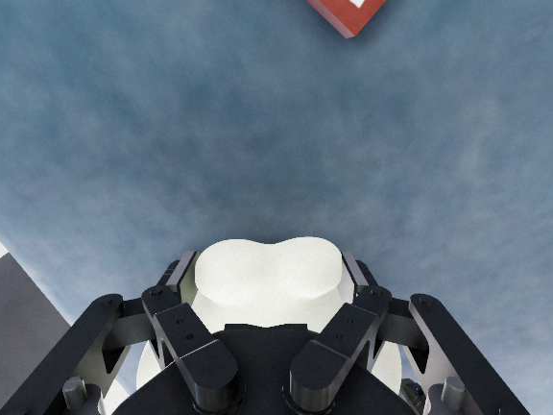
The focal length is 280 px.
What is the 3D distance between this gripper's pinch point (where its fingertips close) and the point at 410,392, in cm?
17.0

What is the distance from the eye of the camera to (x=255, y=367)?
8.7 cm

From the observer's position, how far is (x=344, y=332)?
0.093 m

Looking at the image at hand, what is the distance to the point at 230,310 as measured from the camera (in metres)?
0.161

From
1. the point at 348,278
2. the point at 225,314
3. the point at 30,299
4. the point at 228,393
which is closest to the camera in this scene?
the point at 228,393

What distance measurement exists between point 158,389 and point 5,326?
45.1 cm

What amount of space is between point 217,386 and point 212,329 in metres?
0.097

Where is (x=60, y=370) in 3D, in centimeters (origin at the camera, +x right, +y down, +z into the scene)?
(-6.5, 4.9, 8.4)

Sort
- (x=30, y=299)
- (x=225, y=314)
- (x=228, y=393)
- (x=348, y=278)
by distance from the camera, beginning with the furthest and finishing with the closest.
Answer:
(x=30, y=299)
(x=225, y=314)
(x=348, y=278)
(x=228, y=393)

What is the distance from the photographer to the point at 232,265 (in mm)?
146

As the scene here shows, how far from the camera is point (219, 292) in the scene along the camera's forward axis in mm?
149

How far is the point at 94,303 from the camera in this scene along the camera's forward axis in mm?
114

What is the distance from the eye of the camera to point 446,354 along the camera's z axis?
0.092m

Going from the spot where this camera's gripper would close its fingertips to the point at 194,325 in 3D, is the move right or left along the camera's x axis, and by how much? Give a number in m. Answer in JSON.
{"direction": "left", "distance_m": 0.023}

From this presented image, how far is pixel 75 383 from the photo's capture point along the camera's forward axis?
0.262 ft

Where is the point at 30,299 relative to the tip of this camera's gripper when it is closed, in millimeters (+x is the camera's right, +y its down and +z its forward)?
(-357, 103, 238)

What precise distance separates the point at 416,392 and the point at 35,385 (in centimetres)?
25.3

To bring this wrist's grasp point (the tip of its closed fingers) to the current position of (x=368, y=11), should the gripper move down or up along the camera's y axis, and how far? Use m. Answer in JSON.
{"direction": "up", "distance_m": 0.119}

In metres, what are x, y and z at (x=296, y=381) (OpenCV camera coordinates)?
(0.005, 0.046, 0.073)

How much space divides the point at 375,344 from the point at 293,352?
4.7cm

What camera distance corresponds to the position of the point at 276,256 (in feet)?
0.499

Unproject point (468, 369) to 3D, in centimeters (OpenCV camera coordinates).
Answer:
(5.8, 4.9, 8.7)

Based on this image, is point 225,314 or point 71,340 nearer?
point 71,340

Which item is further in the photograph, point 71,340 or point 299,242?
point 299,242

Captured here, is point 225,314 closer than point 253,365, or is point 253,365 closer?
point 253,365

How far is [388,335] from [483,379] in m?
0.040

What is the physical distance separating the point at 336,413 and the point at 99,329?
0.084 metres
